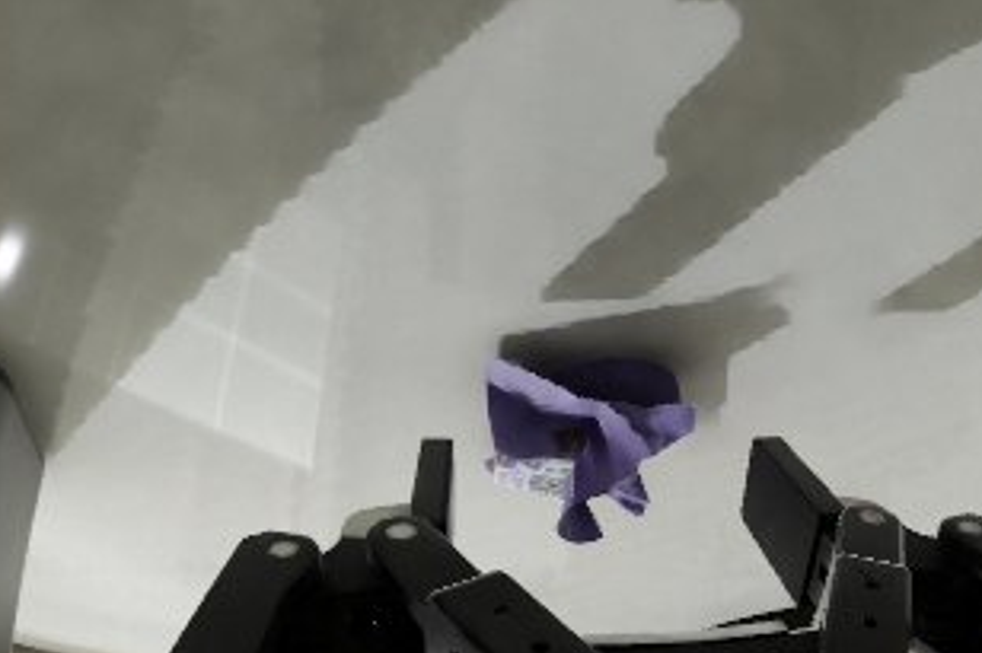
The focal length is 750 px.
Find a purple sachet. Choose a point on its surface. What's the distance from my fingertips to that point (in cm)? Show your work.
Where the fingertips would meet: at (600, 465), depth: about 17.2 cm
Purple sachet: at (578, 450), depth: about 17.0 cm
Forward = object depth - fingertip depth = 17.0 - 17.2 = -0.2 cm
Right of the fingertips: about -0.5 cm
Down from the fingertips: about -0.4 cm
Total distance = sqrt(forward^2 + right^2 + down^2) = sqrt((-0.2)^2 + (-0.5)^2 + (-0.4)^2) = 0.7 cm
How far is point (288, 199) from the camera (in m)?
0.122
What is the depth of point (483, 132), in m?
0.111
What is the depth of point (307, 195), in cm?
12.1
